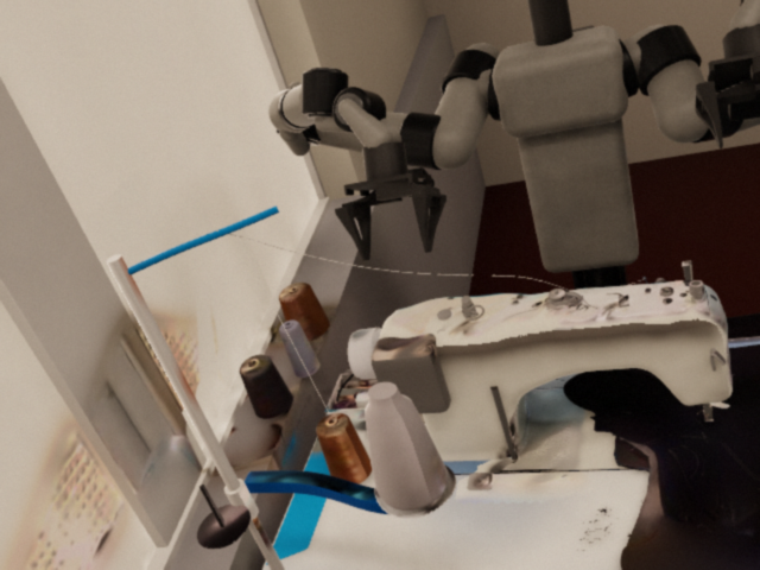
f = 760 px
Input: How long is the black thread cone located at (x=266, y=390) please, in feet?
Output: 0.4 feet
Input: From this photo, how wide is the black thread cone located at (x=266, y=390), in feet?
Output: 0.2 feet
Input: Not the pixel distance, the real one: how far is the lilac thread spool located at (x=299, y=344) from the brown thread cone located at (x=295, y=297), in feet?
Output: 0.4 feet
